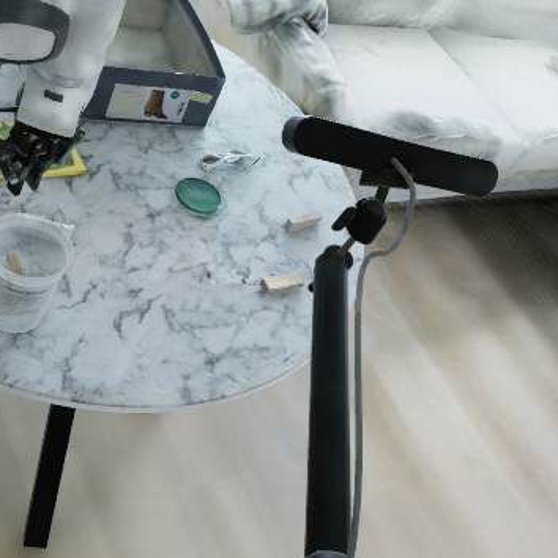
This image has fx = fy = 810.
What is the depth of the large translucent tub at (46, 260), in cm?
113.1
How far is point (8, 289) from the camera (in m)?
1.043
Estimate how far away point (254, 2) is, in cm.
224.2
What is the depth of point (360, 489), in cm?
49.1
